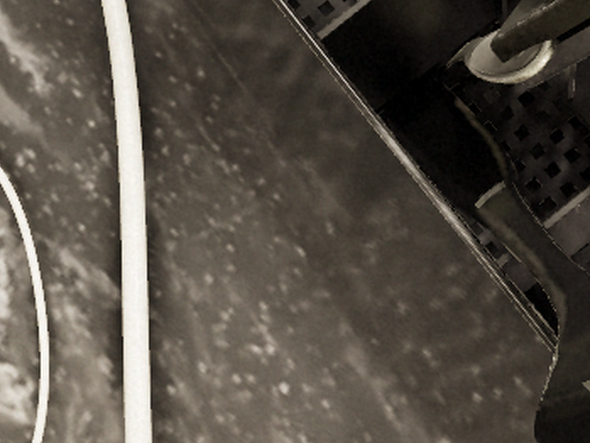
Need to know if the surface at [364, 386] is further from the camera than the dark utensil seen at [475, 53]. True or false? true
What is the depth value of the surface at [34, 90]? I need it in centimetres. 57 centimeters
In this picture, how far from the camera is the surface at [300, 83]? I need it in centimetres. 56 centimeters
